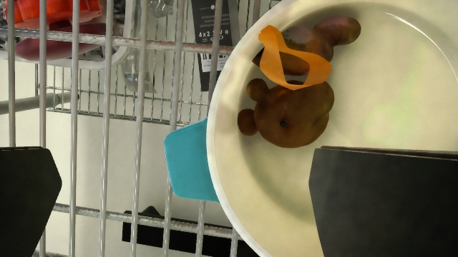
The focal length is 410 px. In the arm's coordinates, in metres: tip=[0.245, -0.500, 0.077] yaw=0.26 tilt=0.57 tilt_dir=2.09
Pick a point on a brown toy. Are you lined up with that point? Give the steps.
Brown toy: at (299, 106)
Where the gripper would land: (249, 105)
Error right in the picture ≈ 0.026 m
Error up in the picture ≈ 0.003 m
Picture right, in the arm's axes = (cos(yaw), sin(yaw)) = (cos(0.26), sin(0.26)) = (0.966, 0.257)
Picture up, in the arm's axes = (-sin(yaw), cos(yaw)) = (-0.257, 0.966)
Move = error right · picture right + error up · picture up = 0.026 · (0.966, 0.257) + 0.003 · (-0.257, 0.966) = (0.024, 0.010) m
Goal = tip + move = (0.245, -0.500) + (0.024, 0.010) = (0.269, -0.490) m
Distance to move = √(0.024² + 0.010²) = 0.026 m
Lined up (within 0.02 m)? 0.026 ≥ 0.02, so no
